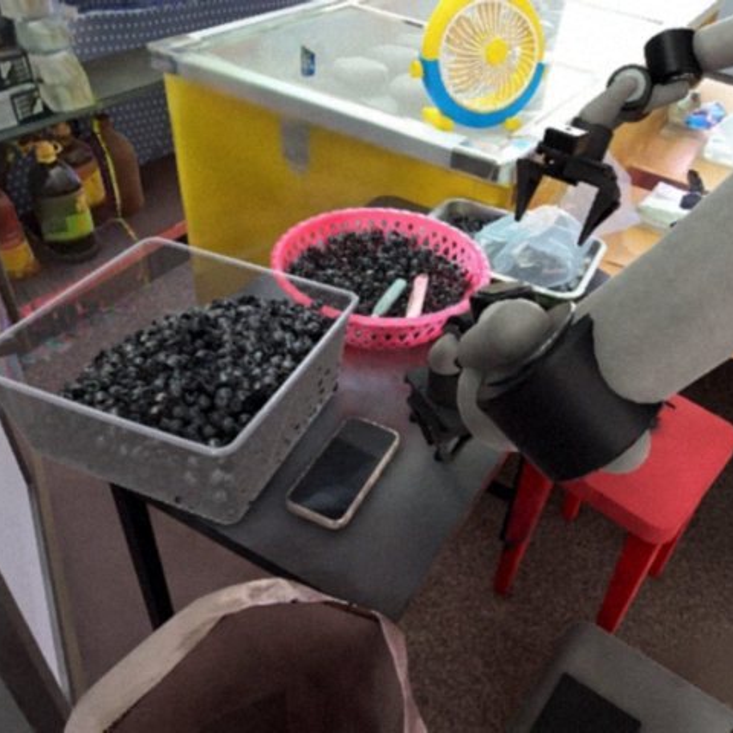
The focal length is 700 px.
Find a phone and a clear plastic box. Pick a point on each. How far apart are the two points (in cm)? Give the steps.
Phone: at (374, 445), depth ≈ 85.2 cm
Clear plastic box: at (156, 263), depth ≈ 92.6 cm
Difference across the image ≈ 37.6 cm
Depth difference = 92.6 - 85.2 = 7.4 cm
Distance = sqrt(difference across the image^2 + depth difference^2) = sqrt(37.6^2 + 7.4^2) = 38.3 cm
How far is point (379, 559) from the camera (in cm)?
74.5
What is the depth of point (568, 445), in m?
0.350
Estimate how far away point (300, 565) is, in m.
0.728
